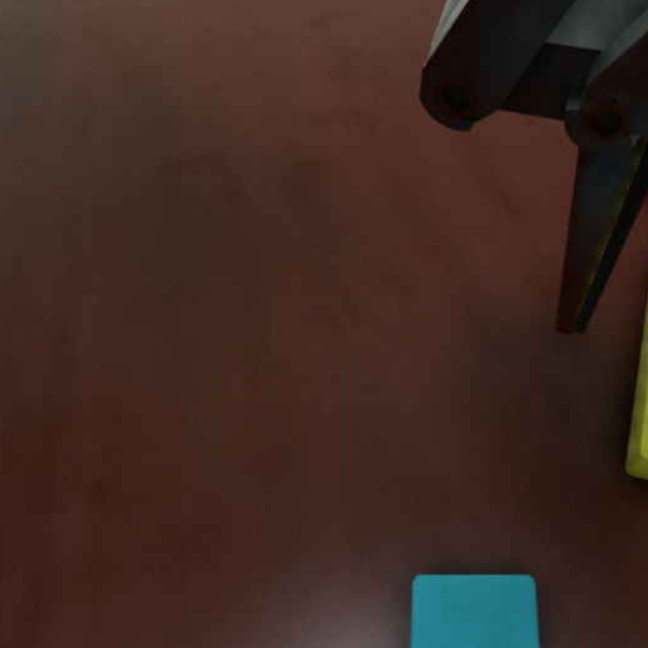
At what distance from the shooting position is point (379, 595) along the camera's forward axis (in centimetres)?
11.5

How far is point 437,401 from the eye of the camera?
0.476 feet

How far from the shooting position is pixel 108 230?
22.5cm

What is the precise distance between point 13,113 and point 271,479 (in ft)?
0.73

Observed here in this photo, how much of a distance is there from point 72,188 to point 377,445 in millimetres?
171

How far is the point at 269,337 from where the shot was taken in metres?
0.18

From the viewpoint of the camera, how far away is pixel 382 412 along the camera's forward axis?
148mm

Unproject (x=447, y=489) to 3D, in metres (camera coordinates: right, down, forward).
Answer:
(0.037, 0.049, 0.127)

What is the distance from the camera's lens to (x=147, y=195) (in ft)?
0.77

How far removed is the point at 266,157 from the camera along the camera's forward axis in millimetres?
236

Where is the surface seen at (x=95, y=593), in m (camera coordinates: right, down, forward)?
(-0.052, 0.073, 0.137)

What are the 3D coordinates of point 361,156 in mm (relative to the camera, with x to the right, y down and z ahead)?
(25, -64, 225)

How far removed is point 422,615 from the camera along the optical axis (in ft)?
0.32

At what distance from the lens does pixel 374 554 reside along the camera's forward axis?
122mm
